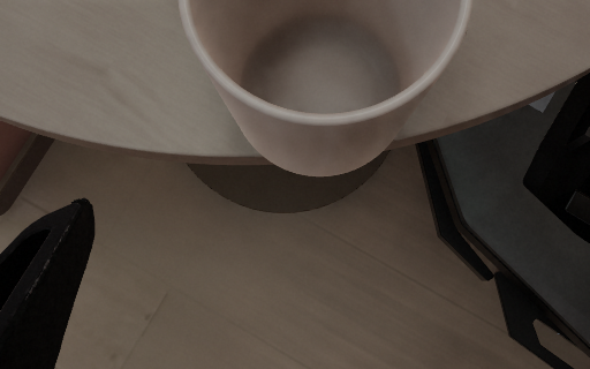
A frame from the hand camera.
What is the forward (approach-axis) distance from the jaw tips to the surface at (243, 68)? Tell me briefly.
Around 0.130 m to go.

How far does the arm still need to advance before the fingertips are even with the surface at (106, 42)? Tell me briefly.
0.155 m more.

How far away from the viewer does the surface at (68, 74) sit? Answer in a sentence.
That's 0.262 m.

Is the surface at (243, 68) leftward or rightward of the gripper? Tell me briefly.
Hmm, left.

